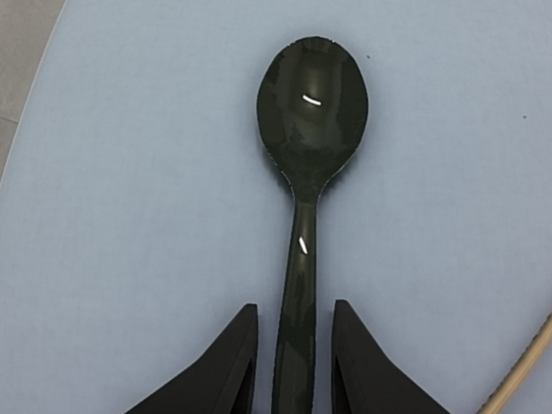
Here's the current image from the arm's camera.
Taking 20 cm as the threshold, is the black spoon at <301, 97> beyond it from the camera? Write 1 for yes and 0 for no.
0
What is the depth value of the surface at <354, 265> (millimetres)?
about 122 mm
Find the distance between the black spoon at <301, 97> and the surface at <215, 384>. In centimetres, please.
about 9.5 cm
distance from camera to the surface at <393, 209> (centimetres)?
about 12.6 cm
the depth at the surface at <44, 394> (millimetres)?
about 115 mm
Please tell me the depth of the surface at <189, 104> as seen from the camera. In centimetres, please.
about 13.9 cm
